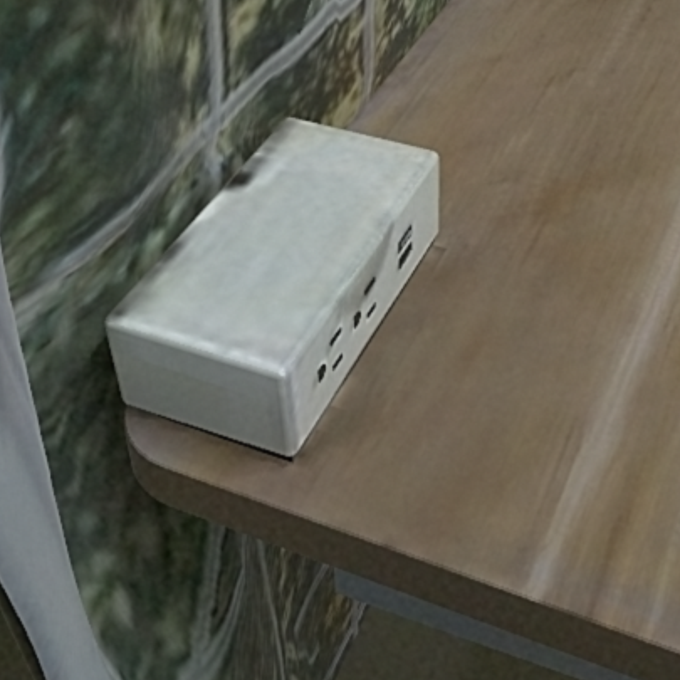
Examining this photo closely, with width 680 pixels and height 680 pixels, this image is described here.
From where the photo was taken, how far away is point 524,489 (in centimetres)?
42.8

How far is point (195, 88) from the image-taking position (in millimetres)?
447

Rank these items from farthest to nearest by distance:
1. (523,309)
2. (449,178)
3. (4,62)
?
(449,178) > (523,309) > (4,62)

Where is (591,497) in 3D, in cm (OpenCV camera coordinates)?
(8.9, 5.6, 42.5)

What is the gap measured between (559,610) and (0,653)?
1.12m

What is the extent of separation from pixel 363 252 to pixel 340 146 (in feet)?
0.23

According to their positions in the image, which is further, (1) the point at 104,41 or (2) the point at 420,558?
(2) the point at 420,558

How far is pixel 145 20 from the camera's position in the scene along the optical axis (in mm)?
387

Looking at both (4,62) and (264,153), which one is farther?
(264,153)

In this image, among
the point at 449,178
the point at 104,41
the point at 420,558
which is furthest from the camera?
the point at 449,178

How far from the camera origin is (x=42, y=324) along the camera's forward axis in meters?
0.43

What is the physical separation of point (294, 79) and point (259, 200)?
80 millimetres

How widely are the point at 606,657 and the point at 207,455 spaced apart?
0.512 feet

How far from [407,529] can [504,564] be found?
0.117 feet

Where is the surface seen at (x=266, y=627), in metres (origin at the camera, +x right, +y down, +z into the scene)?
(-0.040, 0.159, 0.689)

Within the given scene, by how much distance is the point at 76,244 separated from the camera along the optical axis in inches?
16.40

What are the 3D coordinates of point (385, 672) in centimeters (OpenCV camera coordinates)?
(5.2, 36.3, 135.3)

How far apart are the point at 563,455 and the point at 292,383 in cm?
10.4

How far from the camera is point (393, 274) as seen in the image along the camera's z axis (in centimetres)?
48.1

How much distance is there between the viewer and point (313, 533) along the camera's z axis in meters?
0.43

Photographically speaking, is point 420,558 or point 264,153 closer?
point 420,558

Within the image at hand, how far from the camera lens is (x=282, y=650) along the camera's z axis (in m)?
0.76

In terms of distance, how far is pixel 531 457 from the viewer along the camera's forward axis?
438 millimetres
